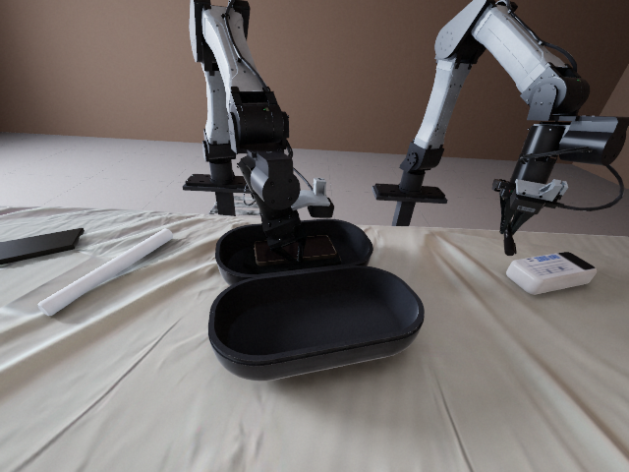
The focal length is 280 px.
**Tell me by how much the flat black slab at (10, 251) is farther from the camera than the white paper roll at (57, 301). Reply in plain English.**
Depth-wise, the flat black slab at (10, 251) exceeds the white paper roll at (57, 301) by 11 cm.

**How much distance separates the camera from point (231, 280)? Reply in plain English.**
Looking through the camera, point (231, 280) is about 48 cm away.

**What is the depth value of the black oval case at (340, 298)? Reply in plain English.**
Relative to the camera, the black oval case at (340, 298) sits at a depth of 49 cm.

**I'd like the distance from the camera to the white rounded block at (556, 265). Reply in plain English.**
The white rounded block at (556, 265) appears at a camera distance of 55 cm.

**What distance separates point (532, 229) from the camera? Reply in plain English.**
Along the camera's viewing axis, point (532, 229) is 183 cm out.

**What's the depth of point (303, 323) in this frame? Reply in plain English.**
Seen from the camera, point (303, 323) lies at a depth of 43 cm.

